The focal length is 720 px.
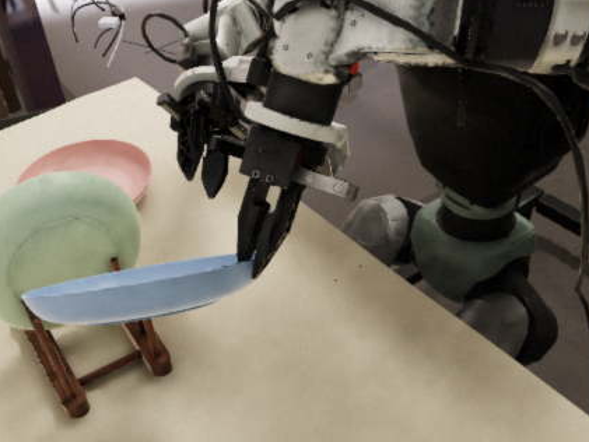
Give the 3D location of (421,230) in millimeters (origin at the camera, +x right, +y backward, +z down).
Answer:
(161, -969, 16)

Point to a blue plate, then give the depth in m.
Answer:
(49, 304), 0.473 m

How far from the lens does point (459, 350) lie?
0.730m

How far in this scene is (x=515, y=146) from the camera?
77.5cm

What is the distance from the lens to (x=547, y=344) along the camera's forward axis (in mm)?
933

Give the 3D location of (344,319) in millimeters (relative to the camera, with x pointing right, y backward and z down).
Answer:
(51, -769, 107)

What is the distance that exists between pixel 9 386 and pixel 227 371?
23.4cm

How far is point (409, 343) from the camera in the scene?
29.13 inches

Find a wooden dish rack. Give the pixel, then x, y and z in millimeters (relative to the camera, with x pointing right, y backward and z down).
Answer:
(76, 407), at (-215, -669, 184)

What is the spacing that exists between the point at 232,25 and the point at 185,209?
0.263 metres

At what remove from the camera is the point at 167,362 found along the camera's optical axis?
0.711 meters

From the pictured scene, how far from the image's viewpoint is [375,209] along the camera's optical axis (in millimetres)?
1053

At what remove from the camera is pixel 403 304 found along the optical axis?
783 millimetres

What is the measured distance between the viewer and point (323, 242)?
2.845ft
